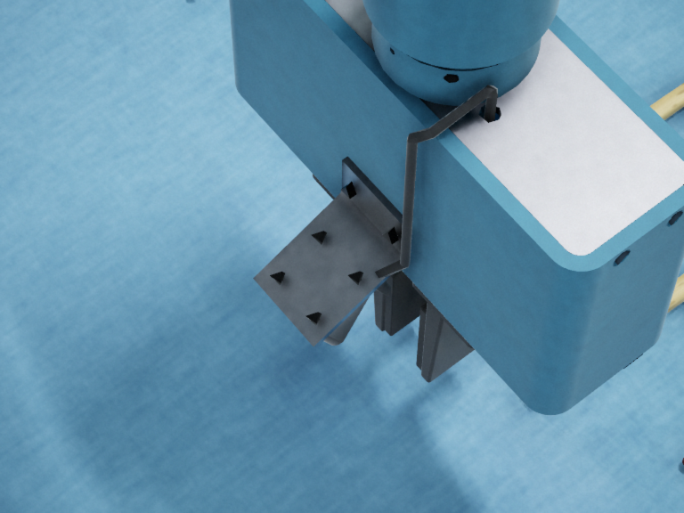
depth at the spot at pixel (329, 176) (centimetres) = 60.1
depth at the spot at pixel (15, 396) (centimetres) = 69.0
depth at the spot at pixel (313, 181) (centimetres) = 73.2
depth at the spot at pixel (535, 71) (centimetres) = 53.1
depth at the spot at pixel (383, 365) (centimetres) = 69.8
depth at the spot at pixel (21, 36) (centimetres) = 75.8
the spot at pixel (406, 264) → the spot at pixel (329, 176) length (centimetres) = 4.1
